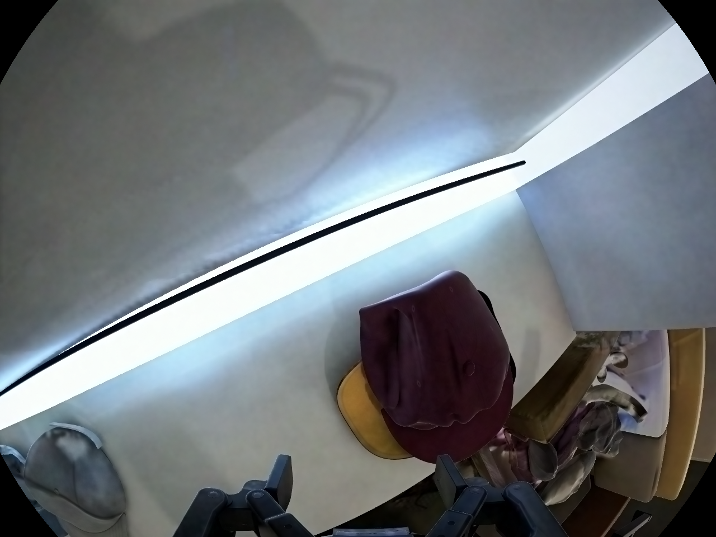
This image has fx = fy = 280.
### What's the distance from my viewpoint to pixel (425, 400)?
20.4 cm

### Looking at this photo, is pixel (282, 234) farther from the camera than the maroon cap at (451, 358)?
yep

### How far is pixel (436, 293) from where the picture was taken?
22.1 cm

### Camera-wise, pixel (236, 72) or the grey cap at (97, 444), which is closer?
pixel (236, 72)

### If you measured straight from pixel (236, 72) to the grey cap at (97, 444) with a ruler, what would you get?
47.7 cm

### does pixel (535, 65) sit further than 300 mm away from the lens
nope

